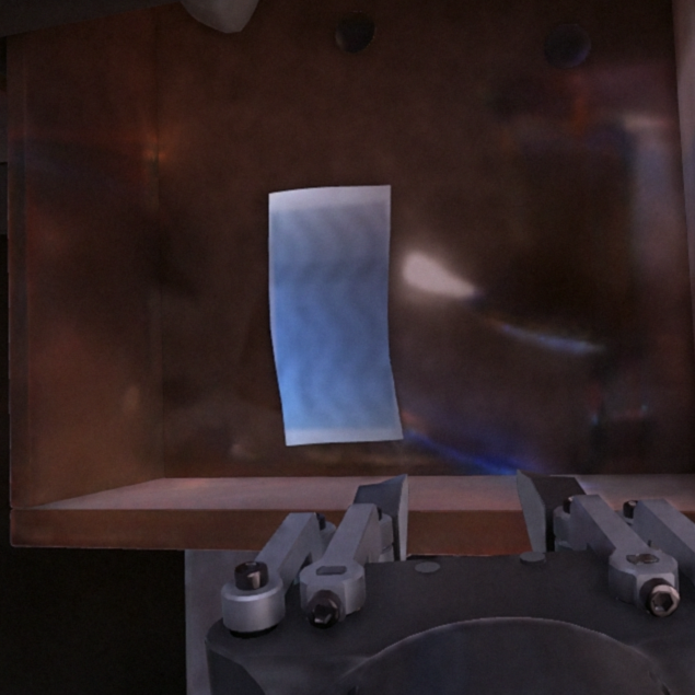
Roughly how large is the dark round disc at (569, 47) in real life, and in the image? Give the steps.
Physical span ≈ 2.5 cm
Endpoints: (543, 47), (591, 47)
Span in the image = 591 - 543 = 48 px
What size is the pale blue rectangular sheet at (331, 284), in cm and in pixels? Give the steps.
Physical span ≈ 14.6 cm
Endpoints: (326, 187), (340, 441)
Span in the image = √((340 - 326)² + (441 - 187)²) = 254 px
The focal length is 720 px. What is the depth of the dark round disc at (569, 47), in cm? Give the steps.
Depth = focal length · physical span / span in the image = 720 · 2.5 / 48 = 37.5 cm
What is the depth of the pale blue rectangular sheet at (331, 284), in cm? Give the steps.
Depth = focal length · physical span / span in the image = 720 · 14.6 / 254 = 41.4 cm
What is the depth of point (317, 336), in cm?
41.4
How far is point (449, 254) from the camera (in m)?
0.41
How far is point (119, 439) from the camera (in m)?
0.41
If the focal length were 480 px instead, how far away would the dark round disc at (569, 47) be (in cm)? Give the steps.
Depth = focal length · physical span / span in the image = 480 · 2.5 / 48 = 25.0 cm
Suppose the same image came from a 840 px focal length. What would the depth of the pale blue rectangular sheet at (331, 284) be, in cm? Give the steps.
Depth = focal length · physical span / span in the image = 840 · 14.6 / 254 = 48.3 cm
